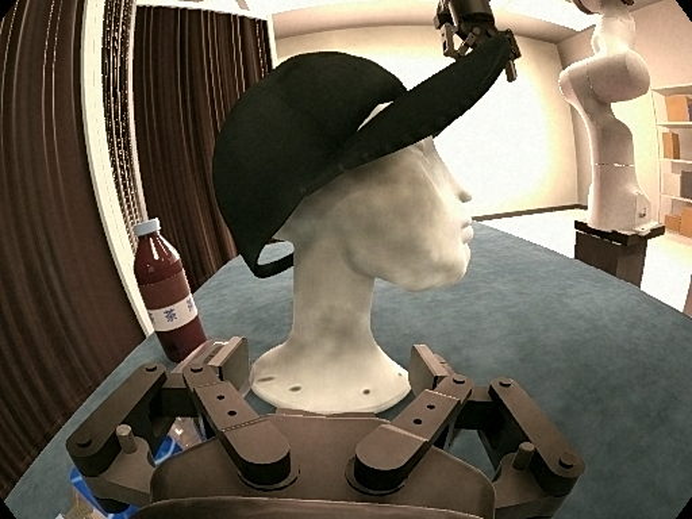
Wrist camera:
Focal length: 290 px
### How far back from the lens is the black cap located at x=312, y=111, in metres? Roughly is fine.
Depth: 0.14 m.

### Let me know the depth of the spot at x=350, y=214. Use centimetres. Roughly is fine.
About 16 cm.

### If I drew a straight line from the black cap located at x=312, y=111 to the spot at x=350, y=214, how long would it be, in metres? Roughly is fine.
I get 0.06 m.

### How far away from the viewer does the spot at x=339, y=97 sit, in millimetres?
Roughly 136 mm from the viewpoint.

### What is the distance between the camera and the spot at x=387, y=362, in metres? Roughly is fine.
Maybe 0.22 m.

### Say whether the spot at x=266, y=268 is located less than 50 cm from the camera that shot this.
yep

